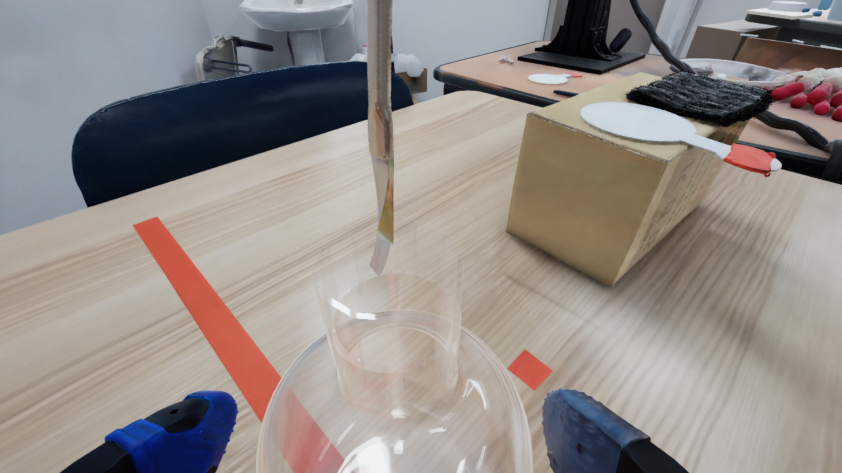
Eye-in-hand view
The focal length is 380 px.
[request] I need to center on the white round paddle at (608, 115). Shift left or right?
1) left
2) right
[reply] 2)
[request] Operator question: is pixel (340, 166) to the gripper's left in this view?
1) Yes
2) No
[reply] 1)
[request] Determine the lateral and vertical displacement of the end effector required to align it with the black fur cloth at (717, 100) in the gripper's own frame.
1) left by 23 cm, up by 6 cm
2) right by 23 cm, down by 6 cm
3) right by 23 cm, up by 6 cm
4) left by 23 cm, down by 6 cm
[reply] 3)
